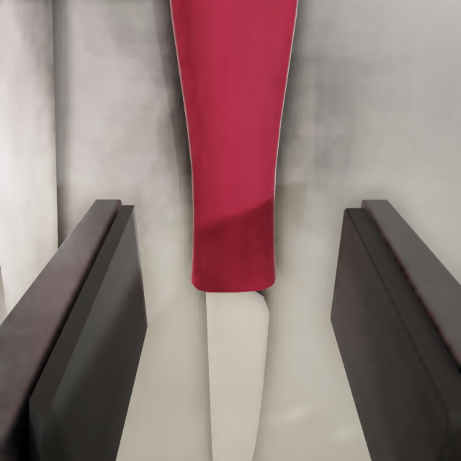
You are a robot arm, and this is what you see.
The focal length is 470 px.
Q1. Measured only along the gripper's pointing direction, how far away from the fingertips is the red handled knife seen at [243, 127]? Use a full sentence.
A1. Ignoring sideways offset, the red handled knife seen at [243, 127] is ahead of the fingertips along the tool axis by 10 millimetres.

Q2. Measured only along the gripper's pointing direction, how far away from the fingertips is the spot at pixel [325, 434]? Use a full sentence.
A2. Ignoring sideways offset, the spot at pixel [325, 434] is ahead of the fingertips along the tool axis by 22 millimetres.

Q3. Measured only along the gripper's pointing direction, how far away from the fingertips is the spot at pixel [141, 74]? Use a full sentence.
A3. Ignoring sideways offset, the spot at pixel [141, 74] is ahead of the fingertips along the tool axis by 17 millimetres.

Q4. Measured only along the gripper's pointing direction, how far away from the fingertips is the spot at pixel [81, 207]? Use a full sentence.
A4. Ignoring sideways offset, the spot at pixel [81, 207] is ahead of the fingertips along the tool axis by 18 millimetres.

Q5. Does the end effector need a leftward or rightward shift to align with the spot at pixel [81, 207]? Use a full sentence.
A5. To center on the spot at pixel [81, 207], the arm must translate left.

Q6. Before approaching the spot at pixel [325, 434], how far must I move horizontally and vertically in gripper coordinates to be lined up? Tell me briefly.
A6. Shift 25 millimetres right and 71 millimetres down.

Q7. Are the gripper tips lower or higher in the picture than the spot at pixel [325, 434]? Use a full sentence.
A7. In the picture, the gripper tips appear higher than the spot at pixel [325, 434].

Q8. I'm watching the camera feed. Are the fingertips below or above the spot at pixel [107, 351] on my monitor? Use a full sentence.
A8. In the picture, the fingertips are above the spot at pixel [107, 351].

